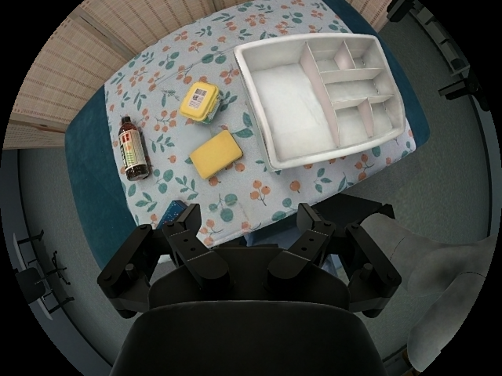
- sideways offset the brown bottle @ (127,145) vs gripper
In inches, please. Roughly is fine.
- My estimate is 13 inches left.
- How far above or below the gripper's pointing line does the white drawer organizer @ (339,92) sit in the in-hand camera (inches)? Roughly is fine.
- Go 5 inches up.
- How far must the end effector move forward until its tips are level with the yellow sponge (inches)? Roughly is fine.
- 10 inches from the fingertips.
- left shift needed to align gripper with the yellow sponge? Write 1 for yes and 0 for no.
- 1
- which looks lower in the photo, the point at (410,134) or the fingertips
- The fingertips are lower in the photo.
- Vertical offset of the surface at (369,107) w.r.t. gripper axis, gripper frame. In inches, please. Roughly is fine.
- You need 5 inches up.
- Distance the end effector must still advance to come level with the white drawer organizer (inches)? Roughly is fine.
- Something like 3 inches.
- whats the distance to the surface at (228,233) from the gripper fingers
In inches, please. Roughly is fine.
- About 12 inches from the surface at (228,233).
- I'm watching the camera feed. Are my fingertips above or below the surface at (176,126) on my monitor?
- In the photo, the fingertips are below the surface at (176,126).
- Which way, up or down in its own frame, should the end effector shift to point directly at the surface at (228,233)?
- Move the gripper down.
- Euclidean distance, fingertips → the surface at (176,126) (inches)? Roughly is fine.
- Around 15 inches, I'd say.
